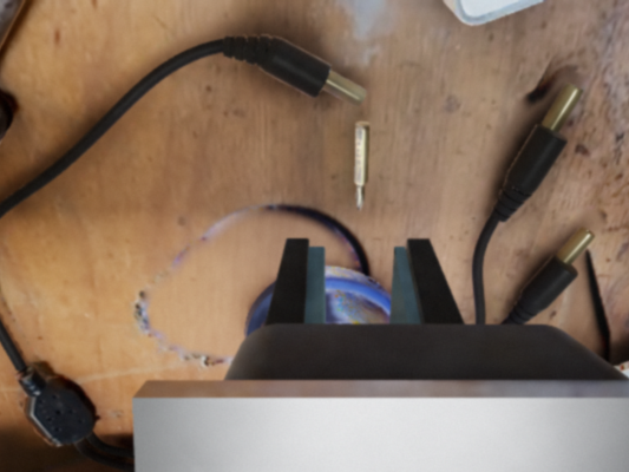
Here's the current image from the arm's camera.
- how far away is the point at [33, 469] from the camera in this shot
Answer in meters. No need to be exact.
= 0.26
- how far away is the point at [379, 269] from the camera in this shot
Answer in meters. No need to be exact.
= 0.20
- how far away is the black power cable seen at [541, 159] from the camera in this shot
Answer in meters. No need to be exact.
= 0.17
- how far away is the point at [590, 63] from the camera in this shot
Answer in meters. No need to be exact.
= 0.17
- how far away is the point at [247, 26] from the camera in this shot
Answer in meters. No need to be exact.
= 0.16
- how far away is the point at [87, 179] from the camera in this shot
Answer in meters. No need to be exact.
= 0.19
